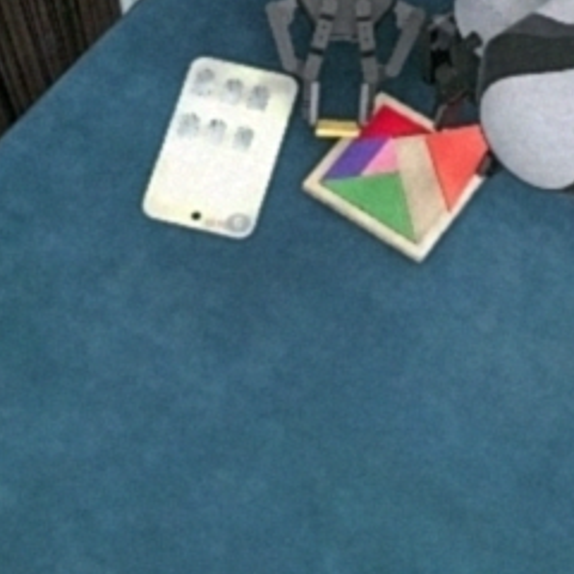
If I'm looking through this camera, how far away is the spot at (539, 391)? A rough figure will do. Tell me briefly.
31 in, roughly.
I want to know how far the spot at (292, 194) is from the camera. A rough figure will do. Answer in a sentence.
It's 34 in away.
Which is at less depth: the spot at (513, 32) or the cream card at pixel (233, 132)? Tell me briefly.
Closer: the spot at (513, 32)
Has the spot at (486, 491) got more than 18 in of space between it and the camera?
yep
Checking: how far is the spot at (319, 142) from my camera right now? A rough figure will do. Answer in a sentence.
I'd estimate 35 in.
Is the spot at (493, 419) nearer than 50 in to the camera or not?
yep
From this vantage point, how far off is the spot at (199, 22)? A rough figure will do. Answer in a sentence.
It's roughly 37 in from the lens.
